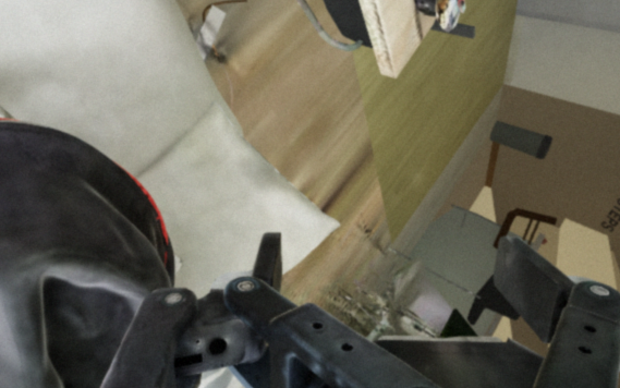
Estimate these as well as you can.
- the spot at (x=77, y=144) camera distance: 32 cm
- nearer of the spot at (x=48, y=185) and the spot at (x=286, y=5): the spot at (x=48, y=185)
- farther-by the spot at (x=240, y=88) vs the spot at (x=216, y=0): 23 cm
